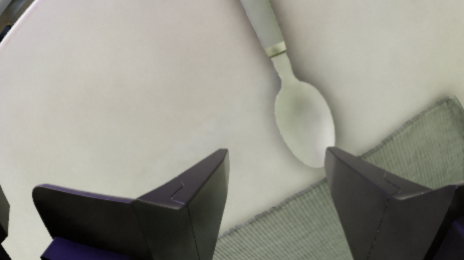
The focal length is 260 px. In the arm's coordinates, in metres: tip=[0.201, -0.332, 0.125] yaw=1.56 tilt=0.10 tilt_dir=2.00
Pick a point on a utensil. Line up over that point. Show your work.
Utensil: pixel (313, 132)
Where the gripper would land: (267, 131)
Error right in the image: about 0.026 m
Error up in the image: about 0.000 m
Image right, in the arm's axes = (cos(yaw), sin(yaw)) = (cos(1.56), sin(1.56)) = (0.011, 1.000)
Image up, in the arm's axes = (-sin(yaw), cos(yaw)) = (-1.000, 0.011)
Move = error right * image right + error up * image up = 0.026 * (0.011, 1.000) + 0.000 * (-1.000, 0.011) = (0.000, 0.026) m
New position = tip + move = (0.201, -0.332) + (0.000, 0.026) = (0.201, -0.306) m
Distance to move = sqrt(0.000^2 + 0.026^2) = 0.026 m
Lined up before the move (within 0.02 m)? 0.026 >= 0.02, so no
